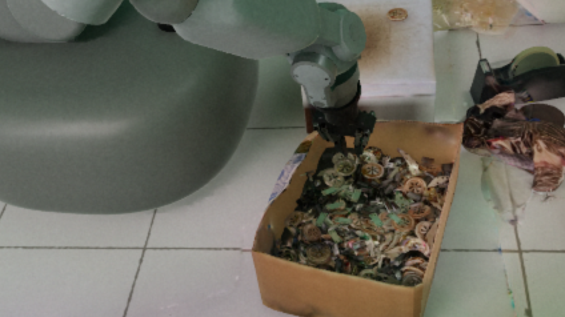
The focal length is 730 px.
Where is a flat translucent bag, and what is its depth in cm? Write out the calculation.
Position in the image: (515, 187)
Endpoints: (481, 180), (527, 198)
Size in the image = sqrt((527 - 481)**2 + (198 - 180)**2) = 49 px
Physical size ~ 7.9 cm
Distance = focal length * physical size / size in the image = 730 * 7.9 / 49 = 117.7 cm
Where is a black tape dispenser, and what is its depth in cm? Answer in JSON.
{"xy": [527, 84], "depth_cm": 131.2}
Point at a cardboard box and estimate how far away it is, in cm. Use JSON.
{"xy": [325, 303], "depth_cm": 104.3}
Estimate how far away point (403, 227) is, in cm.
114.1
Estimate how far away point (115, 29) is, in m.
1.261
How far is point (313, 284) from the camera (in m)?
1.022
